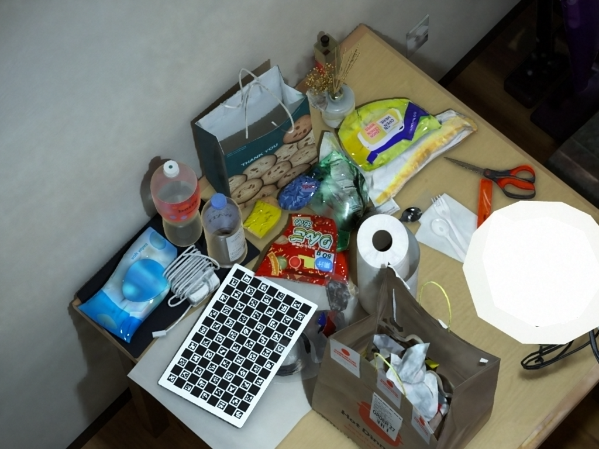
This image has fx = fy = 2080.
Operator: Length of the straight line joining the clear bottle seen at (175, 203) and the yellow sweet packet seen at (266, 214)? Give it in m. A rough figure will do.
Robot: 0.3 meters
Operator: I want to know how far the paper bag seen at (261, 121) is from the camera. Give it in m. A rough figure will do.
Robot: 4.4 meters
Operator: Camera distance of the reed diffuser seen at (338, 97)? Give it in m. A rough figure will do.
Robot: 4.4 meters
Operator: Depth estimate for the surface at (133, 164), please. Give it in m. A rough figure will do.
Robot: 4.1 meters
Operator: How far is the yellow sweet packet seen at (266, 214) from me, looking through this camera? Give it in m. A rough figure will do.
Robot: 4.4 meters
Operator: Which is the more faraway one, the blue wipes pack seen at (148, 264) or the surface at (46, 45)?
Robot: the blue wipes pack seen at (148, 264)
